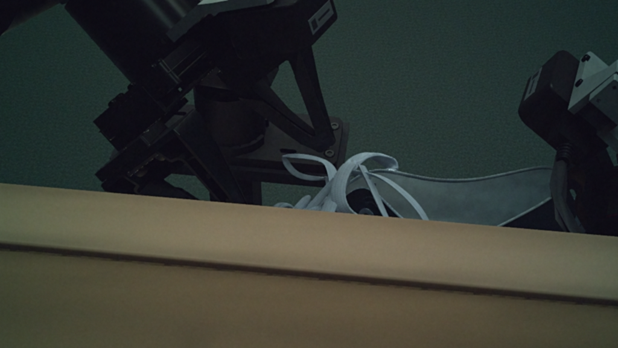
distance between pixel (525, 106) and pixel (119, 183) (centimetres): 20.6
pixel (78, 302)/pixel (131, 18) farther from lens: pixel (131, 18)
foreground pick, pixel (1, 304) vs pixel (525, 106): pixel (1, 304)
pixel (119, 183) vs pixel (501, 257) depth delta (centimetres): 22.9
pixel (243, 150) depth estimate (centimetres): 78.4
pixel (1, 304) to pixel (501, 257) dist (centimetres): 12.5
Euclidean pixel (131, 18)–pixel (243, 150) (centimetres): 34.7
